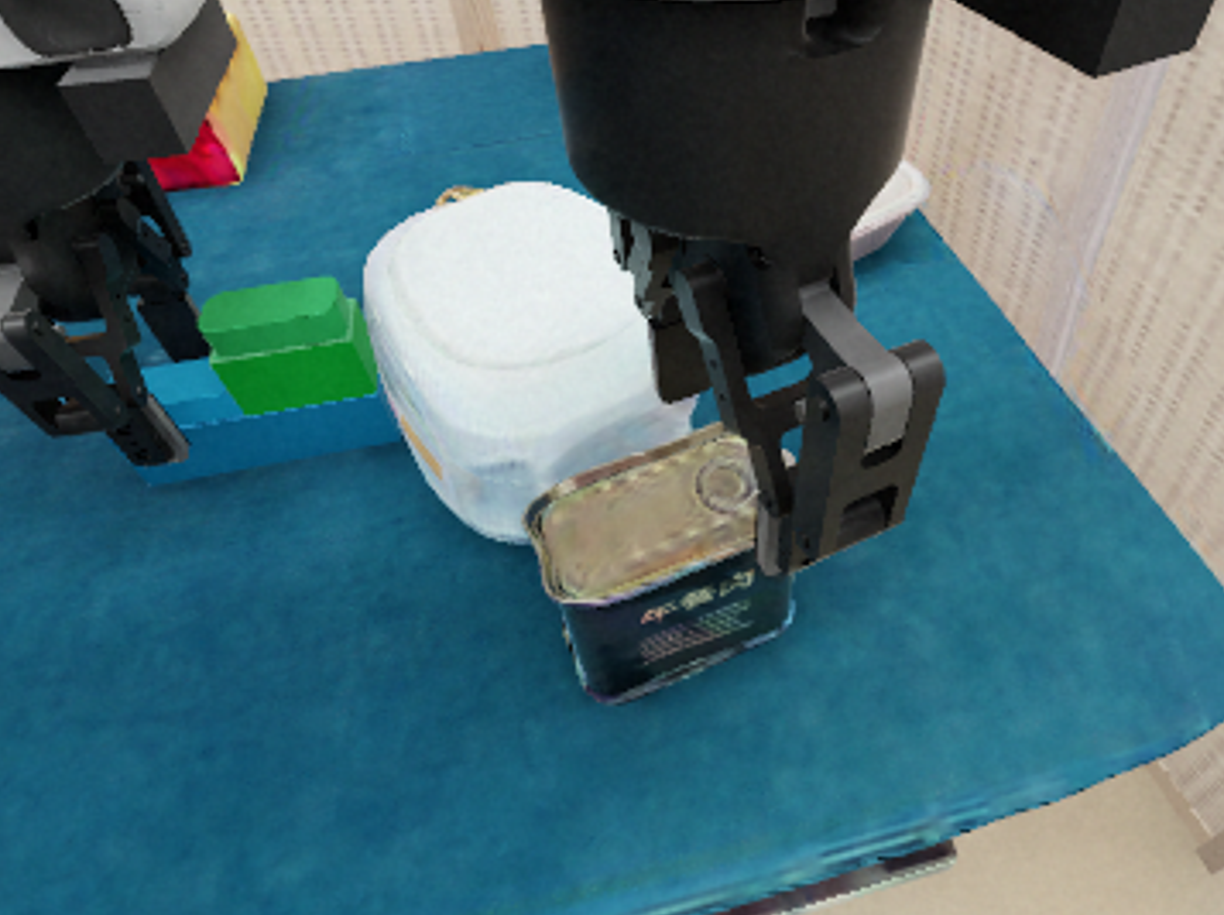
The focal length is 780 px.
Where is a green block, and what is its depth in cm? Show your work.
Location: (269, 323)
Edge pixels: (277, 284), (298, 407)
Size in pixels = √((298 - 277)² + (407 - 284)²) = 125 px
Real size ≈ 5.8 cm
Distance from the camera = focal length × real size / size in pixels = 780 × 5.8 / 125 = 36.2 cm
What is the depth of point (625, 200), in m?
0.153
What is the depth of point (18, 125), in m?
0.250
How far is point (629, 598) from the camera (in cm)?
25.4
